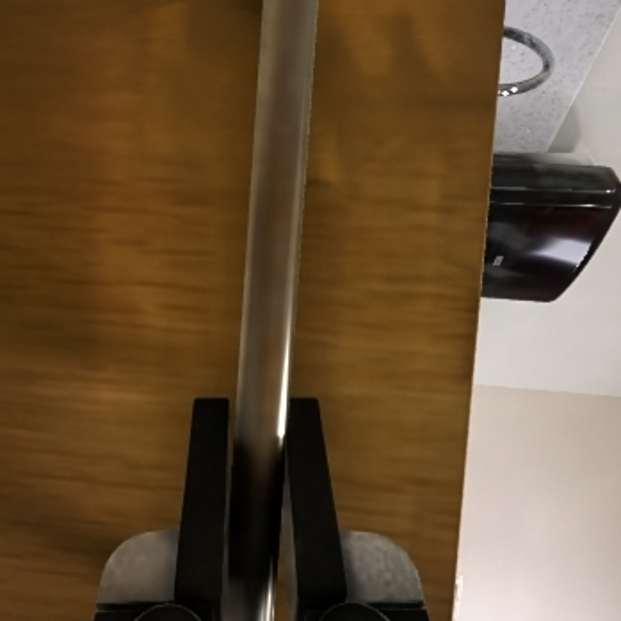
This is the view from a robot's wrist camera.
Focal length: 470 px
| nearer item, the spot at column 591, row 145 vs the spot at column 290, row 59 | spot at column 290, row 59 |
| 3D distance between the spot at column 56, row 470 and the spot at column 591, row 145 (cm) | 131.2 |
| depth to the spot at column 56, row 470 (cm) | 11.7 |
